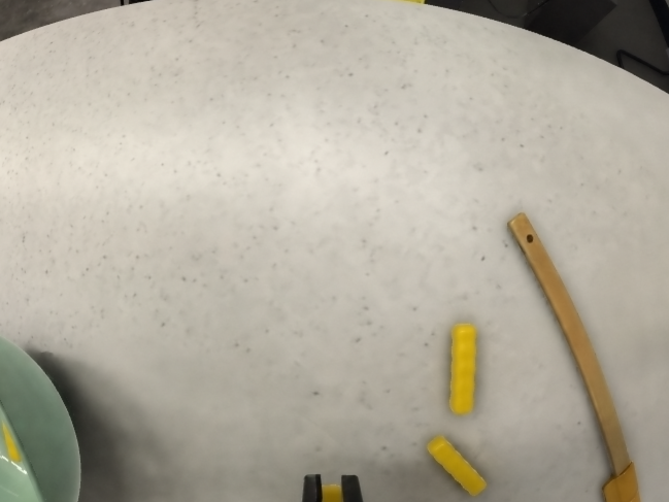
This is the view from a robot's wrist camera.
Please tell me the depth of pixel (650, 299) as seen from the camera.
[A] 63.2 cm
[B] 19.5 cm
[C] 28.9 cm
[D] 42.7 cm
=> [B] 19.5 cm
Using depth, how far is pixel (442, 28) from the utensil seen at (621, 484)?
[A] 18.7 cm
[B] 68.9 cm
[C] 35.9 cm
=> [C] 35.9 cm
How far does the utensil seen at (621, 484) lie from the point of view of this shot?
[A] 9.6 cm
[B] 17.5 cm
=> [B] 17.5 cm
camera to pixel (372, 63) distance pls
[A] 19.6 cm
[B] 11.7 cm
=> [A] 19.6 cm
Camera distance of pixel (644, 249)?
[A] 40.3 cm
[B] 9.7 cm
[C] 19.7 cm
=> [C] 19.7 cm
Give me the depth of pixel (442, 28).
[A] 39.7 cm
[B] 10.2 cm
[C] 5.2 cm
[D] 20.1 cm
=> [D] 20.1 cm
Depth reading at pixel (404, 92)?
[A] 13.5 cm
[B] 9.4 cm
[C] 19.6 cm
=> [C] 19.6 cm
